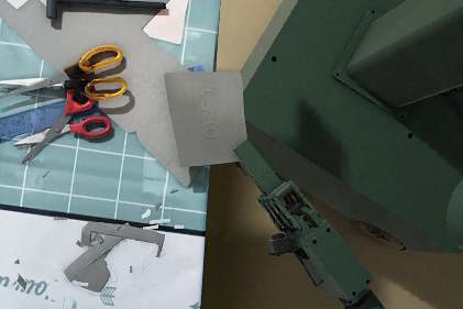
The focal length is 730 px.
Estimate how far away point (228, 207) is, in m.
1.796
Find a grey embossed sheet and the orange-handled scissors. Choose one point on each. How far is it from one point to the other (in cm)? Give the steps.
Grey embossed sheet: at (215, 123), depth ≈ 94.3 cm
Orange-handled scissors: at (43, 83), depth ≈ 94.1 cm
Difference in the image plane ≈ 22.8 cm
Depth difference = 94.3 - 94.1 = 0.2 cm
Total distance = √(difference in the image plane² + depth difference²) = √(22.8² + 0.2²) = 22.8 cm
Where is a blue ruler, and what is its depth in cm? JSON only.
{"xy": [25, 118], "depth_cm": 94.5}
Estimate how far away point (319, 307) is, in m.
1.788
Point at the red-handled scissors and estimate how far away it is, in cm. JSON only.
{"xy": [58, 129], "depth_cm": 94.4}
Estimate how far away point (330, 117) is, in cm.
153.7
